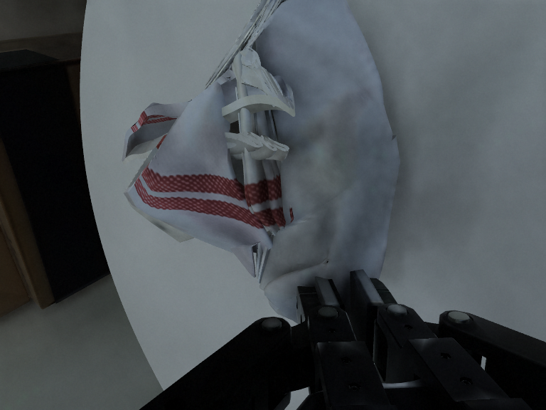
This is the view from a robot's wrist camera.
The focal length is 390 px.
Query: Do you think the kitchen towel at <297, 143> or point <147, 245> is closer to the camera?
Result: kitchen towel at <297, 143>
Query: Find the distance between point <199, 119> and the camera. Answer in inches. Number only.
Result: 6.2
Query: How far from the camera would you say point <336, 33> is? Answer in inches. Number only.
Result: 5.4
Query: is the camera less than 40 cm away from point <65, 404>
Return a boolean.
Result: false
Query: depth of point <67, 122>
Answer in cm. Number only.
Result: 83.4
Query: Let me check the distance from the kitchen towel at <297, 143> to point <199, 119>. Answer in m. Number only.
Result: 0.041
